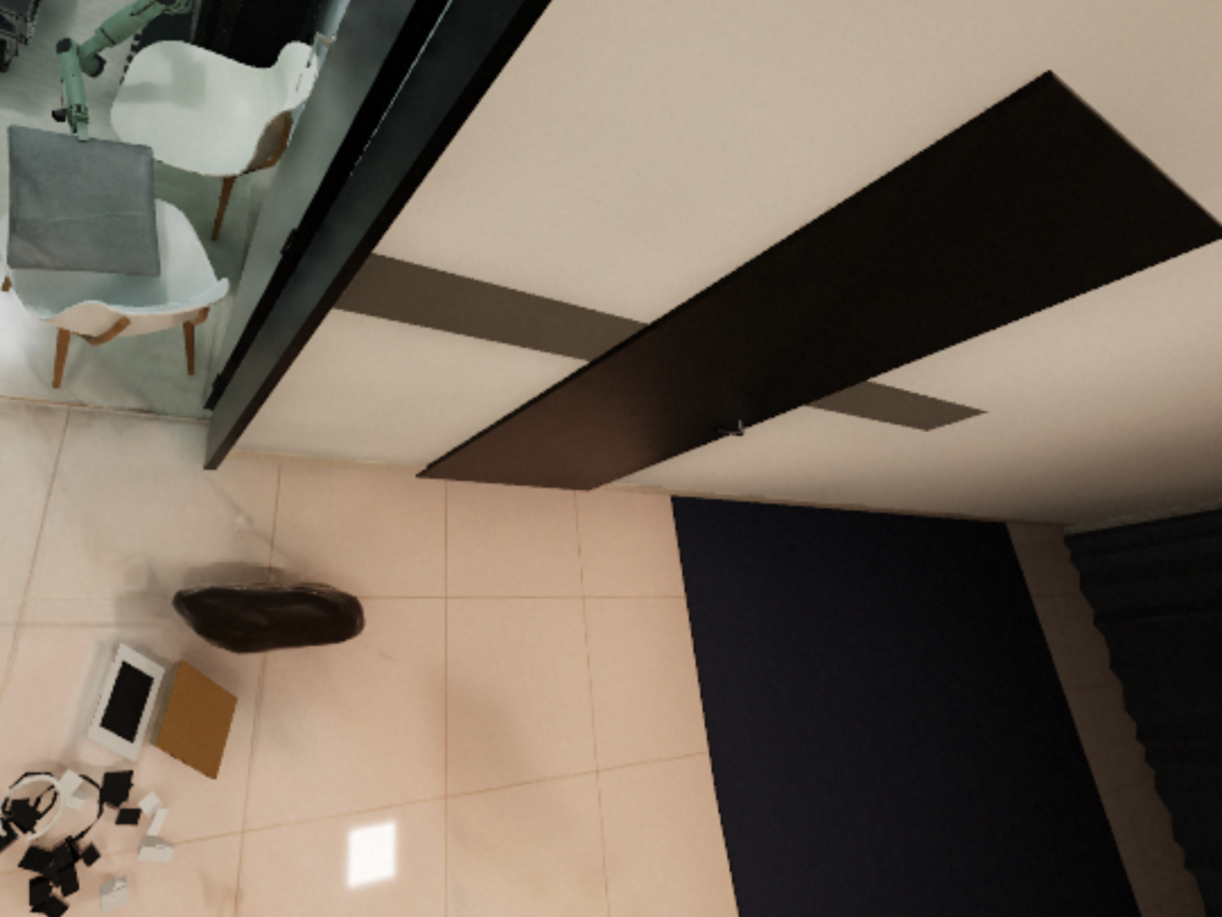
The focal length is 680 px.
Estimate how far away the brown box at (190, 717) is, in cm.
168.6
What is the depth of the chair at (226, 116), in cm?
206.7
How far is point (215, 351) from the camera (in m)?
2.271
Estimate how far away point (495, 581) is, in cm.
253.4
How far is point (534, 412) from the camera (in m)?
1.964
